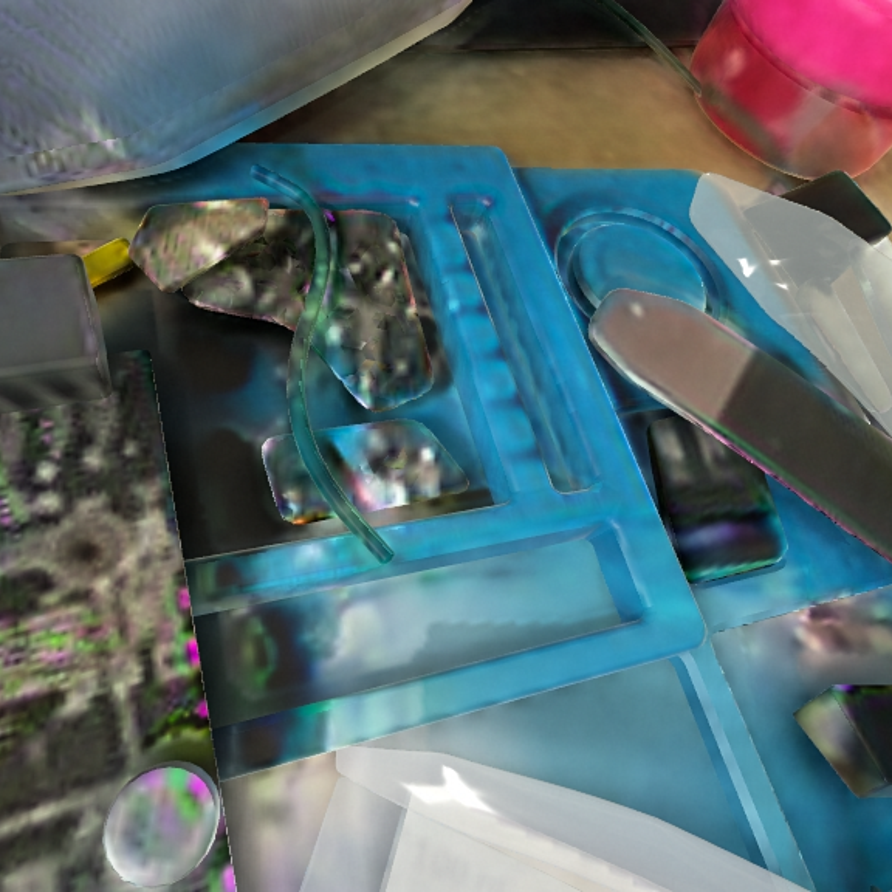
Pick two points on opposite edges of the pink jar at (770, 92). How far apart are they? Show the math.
True size: about 4.6 cm
Opposite edges: (692, 53), (885, 151)
Apparent size = sqrt((885 - 692)^2 + (151 - 53)^2) = 216 px
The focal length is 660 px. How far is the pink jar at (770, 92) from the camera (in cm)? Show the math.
Distance from the camera = focal length * true size / apparent size = 660 * 4.6 / 216 = 14.1 cm
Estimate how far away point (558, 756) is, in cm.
7.7
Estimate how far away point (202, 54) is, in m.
0.08
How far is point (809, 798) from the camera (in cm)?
8.1
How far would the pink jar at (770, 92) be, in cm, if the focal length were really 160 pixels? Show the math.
Distance from the camera = focal length * true size / apparent size = 160 * 4.6 / 216 = 3.4 cm
